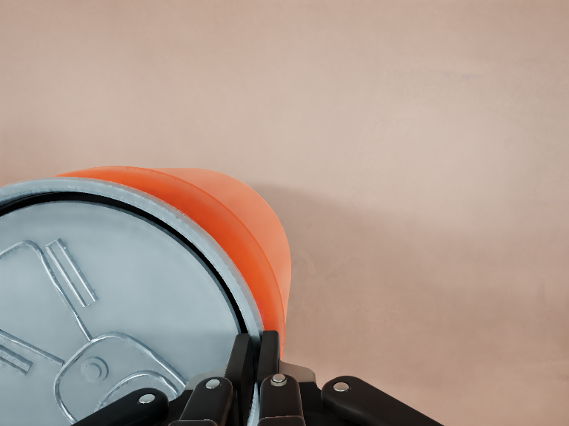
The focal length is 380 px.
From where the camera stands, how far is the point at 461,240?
0.423m

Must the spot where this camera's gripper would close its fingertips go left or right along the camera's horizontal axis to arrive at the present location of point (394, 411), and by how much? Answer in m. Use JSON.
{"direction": "right", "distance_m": 0.039}

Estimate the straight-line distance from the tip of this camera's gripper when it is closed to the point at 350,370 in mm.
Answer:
314

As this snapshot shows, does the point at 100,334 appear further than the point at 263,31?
No

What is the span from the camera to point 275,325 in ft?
0.603

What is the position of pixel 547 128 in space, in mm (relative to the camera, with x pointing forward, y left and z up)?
(410, -282, 91)

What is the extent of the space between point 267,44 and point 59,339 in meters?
0.334

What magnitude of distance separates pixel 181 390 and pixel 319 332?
28.5 cm

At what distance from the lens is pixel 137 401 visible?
0.110m

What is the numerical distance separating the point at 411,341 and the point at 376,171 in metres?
0.198

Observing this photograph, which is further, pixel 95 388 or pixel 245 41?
pixel 245 41

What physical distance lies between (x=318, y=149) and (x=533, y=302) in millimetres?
300

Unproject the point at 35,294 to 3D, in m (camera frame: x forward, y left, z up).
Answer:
(0.166, 0.108, -0.036)

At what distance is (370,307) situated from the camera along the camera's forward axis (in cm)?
43.0

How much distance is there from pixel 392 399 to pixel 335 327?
1.114ft

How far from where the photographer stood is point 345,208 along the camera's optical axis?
417 mm

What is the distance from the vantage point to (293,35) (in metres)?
0.395

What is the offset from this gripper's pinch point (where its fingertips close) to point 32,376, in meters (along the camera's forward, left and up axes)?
(0.008, 0.102, -0.012)

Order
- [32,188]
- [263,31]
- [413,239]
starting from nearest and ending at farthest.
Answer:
[32,188] → [263,31] → [413,239]

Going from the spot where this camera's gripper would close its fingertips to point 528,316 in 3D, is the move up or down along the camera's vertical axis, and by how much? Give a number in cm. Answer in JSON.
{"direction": "down", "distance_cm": 5.7}

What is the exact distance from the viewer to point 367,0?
1.286 ft

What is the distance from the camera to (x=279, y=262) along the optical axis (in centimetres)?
24.3

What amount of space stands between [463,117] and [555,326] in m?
0.263

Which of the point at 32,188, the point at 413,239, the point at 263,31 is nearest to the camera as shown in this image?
the point at 32,188

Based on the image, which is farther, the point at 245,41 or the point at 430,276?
the point at 430,276

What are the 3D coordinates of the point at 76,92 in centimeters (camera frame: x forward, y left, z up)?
(39.8, 21.6, 12.6)

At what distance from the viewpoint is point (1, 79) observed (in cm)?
39.5
